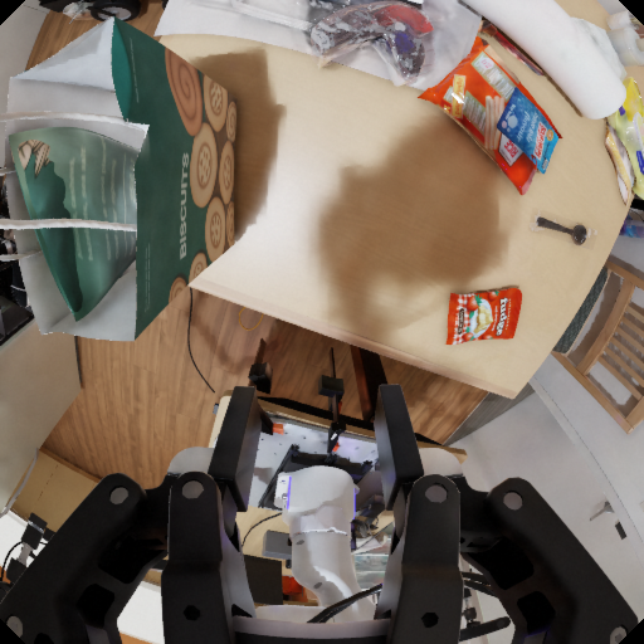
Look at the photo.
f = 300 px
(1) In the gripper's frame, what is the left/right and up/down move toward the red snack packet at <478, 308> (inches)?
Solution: 10.2 to the right and 4.7 down
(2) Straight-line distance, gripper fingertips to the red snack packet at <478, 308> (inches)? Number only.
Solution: 17.1
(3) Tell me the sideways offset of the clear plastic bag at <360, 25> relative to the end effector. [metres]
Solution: 0.046 to the right
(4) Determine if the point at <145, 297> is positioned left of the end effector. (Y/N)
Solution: Y.
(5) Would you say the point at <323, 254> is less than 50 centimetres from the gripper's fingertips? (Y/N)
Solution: Y.
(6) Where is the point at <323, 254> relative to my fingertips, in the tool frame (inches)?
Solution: 0.2 to the right, 1.7 down and 13.5 forward
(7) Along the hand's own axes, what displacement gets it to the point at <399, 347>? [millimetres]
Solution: 135 to the right, 205 down and 347 forward
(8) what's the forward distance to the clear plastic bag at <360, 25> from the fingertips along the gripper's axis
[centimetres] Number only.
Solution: 28.0
